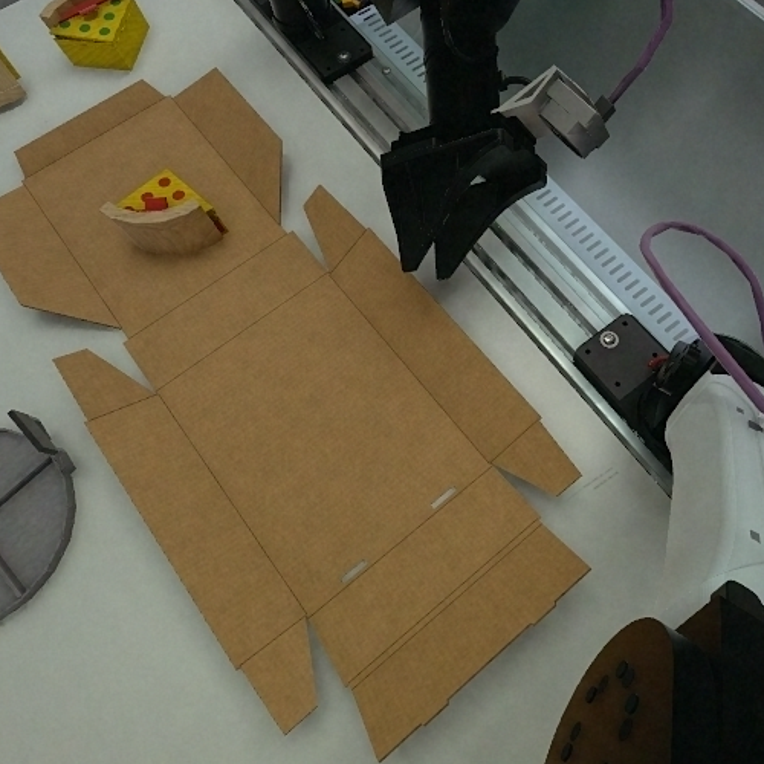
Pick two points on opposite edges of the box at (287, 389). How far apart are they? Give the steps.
Actual span ≈ 30.4 cm
Edges: (134, 504), (424, 288)
Span in pixels = √((424 - 134)² + (504 - 288)²) = 362 px
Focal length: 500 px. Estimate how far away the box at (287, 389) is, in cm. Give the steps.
Depth = focal length × actual span / span in pixels = 500 × 30.4 / 362 = 42.0 cm
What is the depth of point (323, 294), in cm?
48.5
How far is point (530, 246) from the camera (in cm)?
49.8
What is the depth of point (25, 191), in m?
0.526
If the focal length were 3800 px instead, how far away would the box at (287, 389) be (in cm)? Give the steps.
Depth = focal length × actual span / span in pixels = 3800 × 30.4 / 362 = 319.1 cm
